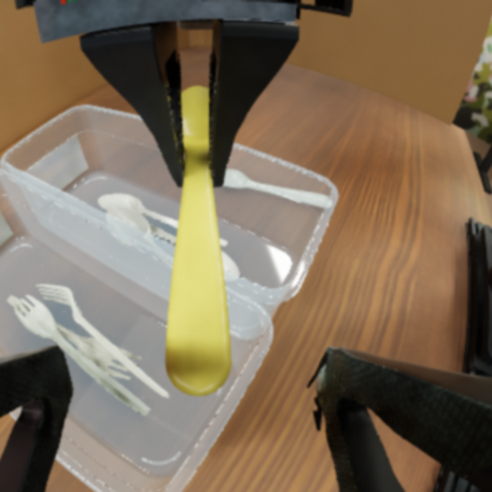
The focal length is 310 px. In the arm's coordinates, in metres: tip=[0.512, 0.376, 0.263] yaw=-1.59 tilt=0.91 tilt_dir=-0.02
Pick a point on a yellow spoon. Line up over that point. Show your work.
Yellow spoon: pixel (196, 339)
Spot straight below the gripper: (200, 434)
Error right in the picture ≈ 0.000 m
Error up in the picture ≈ 0.018 m
Picture right, in the arm's axes = (cos(yaw), sin(yaw)) = (cos(-1.59), sin(-1.59)) = (-0.019, -1.000)
Picture up, in the arm's axes = (-sin(yaw), cos(yaw)) = (1.000, -0.019)
Move = error right · picture right + error up · picture up = 0.000 · (-0.019, -1.000) + 0.018 · (1.000, -0.019) = (0.018, 0.000) m
New position = tip + move = (0.512, 0.376) + (0.018, 0.000) = (0.530, 0.376) m
Distance to move = √(0.018² + 0.000²) = 0.018 m
Lined up before the move (within 0.02 m)? 0.018 < 0.02, so yes
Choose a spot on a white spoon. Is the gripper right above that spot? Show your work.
White spoon: pixel (125, 200)
Spot straight below the gripper: (200, 434)
Error right in the picture ≈ -0.086 m
Error up in the picture ≈ 0.236 m
Picture right, in the arm's axes = (cos(yaw), sin(yaw)) = (cos(-1.59), sin(-1.59)) = (-0.019, -1.000)
Picture up, in the arm's axes = (-sin(yaw), cos(yaw)) = (1.000, -0.019)
Move = error right · picture right + error up · picture up = -0.086 · (-0.019, -1.000) + 0.236 · (1.000, -0.019) = (0.238, 0.082) m
New position = tip + move = (0.512, 0.376) + (0.238, 0.082) = (0.750, 0.458) m
Distance to move = √(0.238² + 0.082²) = 0.252 m
Lined up (within 0.02 m)? 0.252 ≥ 0.02, so no
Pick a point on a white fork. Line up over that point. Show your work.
White fork: pixel (89, 347)
Spot straight below the gripper: (200, 434)
Error right in the picture ≈ -0.093 m
Error up in the picture ≈ 0.066 m
Picture right, in the arm's axes = (cos(yaw), sin(yaw)) = (cos(-1.59), sin(-1.59)) = (-0.019, -1.000)
Picture up, in the arm's axes = (-sin(yaw), cos(yaw)) = (1.000, -0.019)
Move = error right · picture right + error up · picture up = -0.093 · (-0.019, -1.000) + 0.066 · (1.000, -0.019) = (0.068, 0.092) m
New position = tip + move = (0.512, 0.376) + (0.068, 0.092) = (0.580, 0.468) m
Distance to move = √(0.068² + 0.092²) = 0.114 m
Lined up before the move (within 0.02 m)? 0.114 ≥ 0.02, so no
